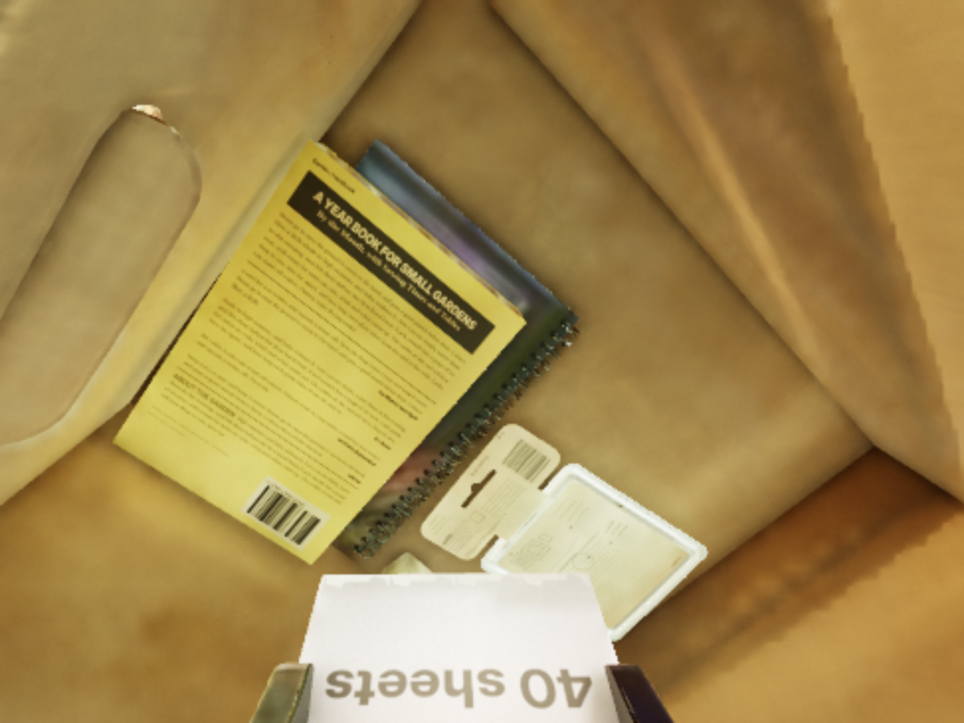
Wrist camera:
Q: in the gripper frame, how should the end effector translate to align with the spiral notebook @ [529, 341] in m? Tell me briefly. 0.049 meters to the right and 0.065 meters up.
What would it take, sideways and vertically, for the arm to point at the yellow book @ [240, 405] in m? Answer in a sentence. I'd say 0.116 meters to the left and 0.030 meters up.
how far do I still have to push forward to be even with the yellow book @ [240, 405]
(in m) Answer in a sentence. I'd say 0.218 meters.
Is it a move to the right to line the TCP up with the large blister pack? Yes.
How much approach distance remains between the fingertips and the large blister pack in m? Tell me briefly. Still 0.262 meters.
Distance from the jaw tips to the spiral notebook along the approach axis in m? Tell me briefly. About 0.242 meters, forward only.
